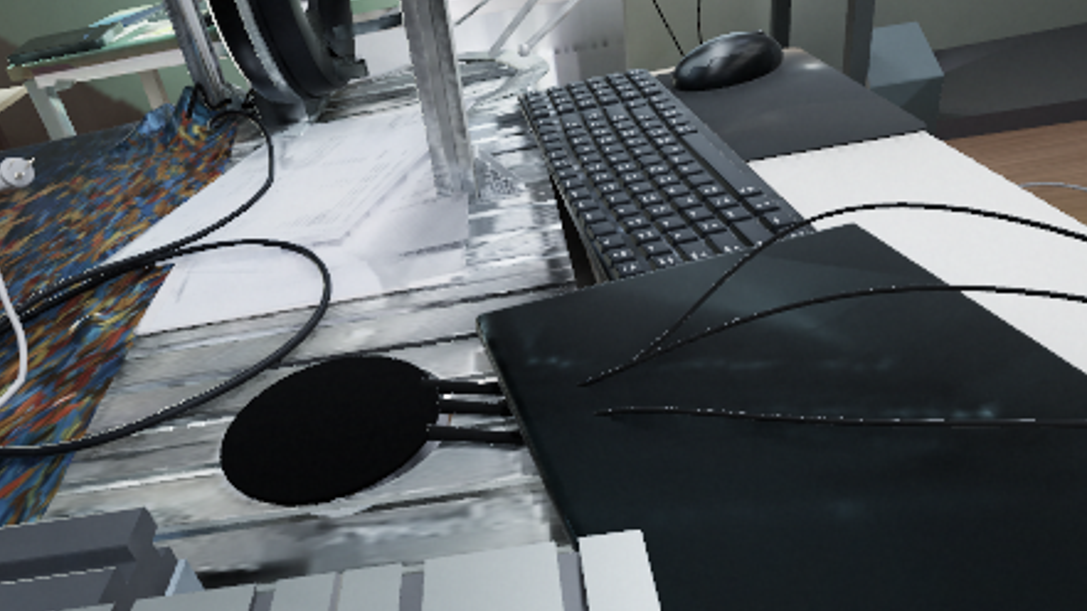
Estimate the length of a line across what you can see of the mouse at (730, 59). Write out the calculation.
Physical size ≈ 10.4 cm
Edge pixels: (673, 74), (781, 47)
Size in the image = √((781 - 673)² + (74 - 47)²) = 111 px
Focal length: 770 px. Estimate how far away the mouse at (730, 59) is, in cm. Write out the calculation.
Distance = focal length × physical size / size in the image = 770 × 10.4 / 111 = 72.1 cm
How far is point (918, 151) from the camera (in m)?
0.542
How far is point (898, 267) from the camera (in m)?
0.380
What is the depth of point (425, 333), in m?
0.436
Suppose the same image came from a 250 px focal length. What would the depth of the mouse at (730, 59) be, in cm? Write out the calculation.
Distance = focal length × physical size / size in the image = 250 × 10.4 / 111 = 23.4 cm
